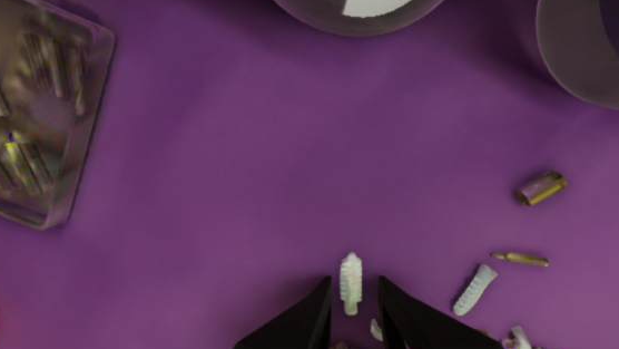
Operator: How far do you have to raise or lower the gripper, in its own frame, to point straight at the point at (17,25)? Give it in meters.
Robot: up by 0.130m
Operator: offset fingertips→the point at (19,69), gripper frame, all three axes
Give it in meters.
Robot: left by 0.161m, up by 0.110m, forward by 0.005m
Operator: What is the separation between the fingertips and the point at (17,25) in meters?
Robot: 0.205m
